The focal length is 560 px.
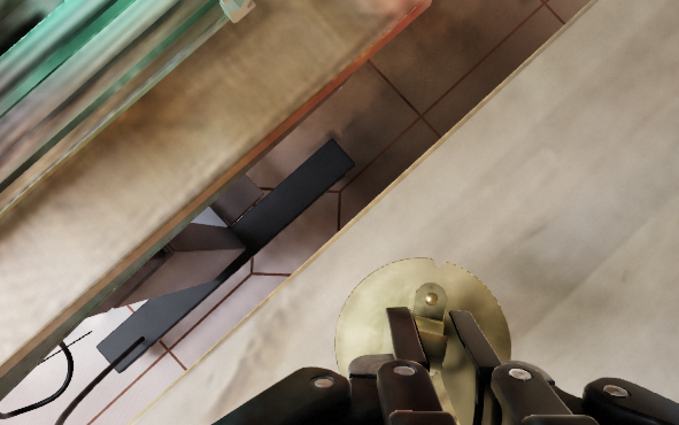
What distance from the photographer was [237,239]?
103.8 centimetres

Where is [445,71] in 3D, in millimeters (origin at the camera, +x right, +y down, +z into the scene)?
(222, -296, 1172)

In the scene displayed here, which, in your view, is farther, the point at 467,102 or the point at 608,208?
the point at 467,102

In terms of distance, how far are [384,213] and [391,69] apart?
967 millimetres

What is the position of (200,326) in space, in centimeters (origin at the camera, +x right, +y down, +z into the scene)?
(-28.7, 23.6, 115.0)

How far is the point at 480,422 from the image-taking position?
0.437 ft

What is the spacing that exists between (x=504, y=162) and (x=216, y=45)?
17.1 cm

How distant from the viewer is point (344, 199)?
116.1 centimetres

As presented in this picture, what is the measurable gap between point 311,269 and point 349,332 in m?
0.069

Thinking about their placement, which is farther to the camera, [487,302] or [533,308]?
[533,308]

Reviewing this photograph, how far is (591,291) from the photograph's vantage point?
25.6 cm

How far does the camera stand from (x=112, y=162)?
309 millimetres

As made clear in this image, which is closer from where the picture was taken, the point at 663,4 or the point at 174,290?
the point at 663,4

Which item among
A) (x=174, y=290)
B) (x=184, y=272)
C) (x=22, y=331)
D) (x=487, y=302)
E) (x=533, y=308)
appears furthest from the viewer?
(x=174, y=290)

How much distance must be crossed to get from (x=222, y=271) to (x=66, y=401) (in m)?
0.446

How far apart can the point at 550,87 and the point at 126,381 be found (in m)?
1.112

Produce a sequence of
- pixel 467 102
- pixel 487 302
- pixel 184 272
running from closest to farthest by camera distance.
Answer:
pixel 487 302, pixel 184 272, pixel 467 102

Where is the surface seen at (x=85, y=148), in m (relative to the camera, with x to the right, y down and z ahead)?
(-0.141, -0.035, 0.309)

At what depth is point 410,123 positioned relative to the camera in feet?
3.829

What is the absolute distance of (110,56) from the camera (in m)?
0.265

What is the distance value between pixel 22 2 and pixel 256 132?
0.144 meters

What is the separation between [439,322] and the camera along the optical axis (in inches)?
7.33

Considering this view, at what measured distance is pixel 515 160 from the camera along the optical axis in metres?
0.259
